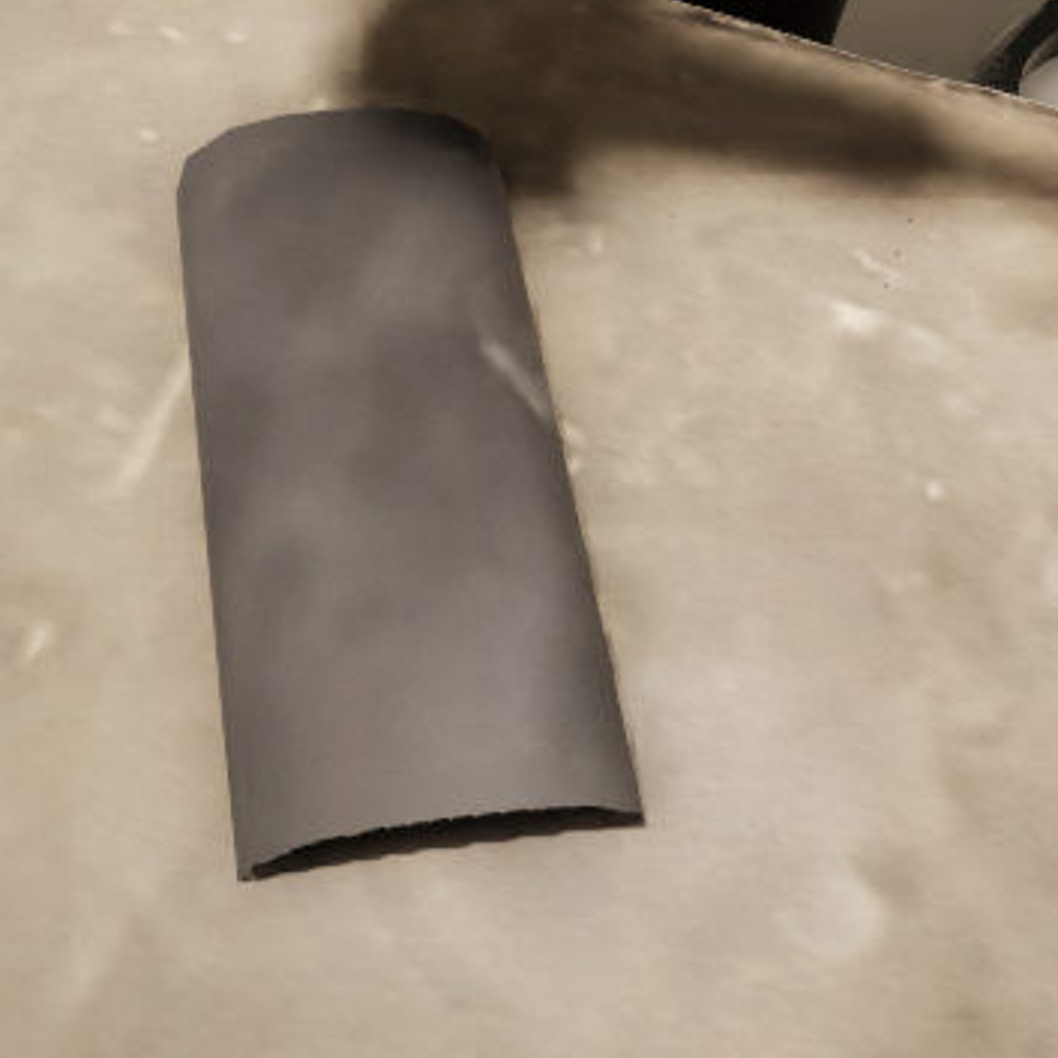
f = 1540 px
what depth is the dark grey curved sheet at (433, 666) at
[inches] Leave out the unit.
7.5
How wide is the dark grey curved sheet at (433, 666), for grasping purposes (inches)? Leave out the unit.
2.0
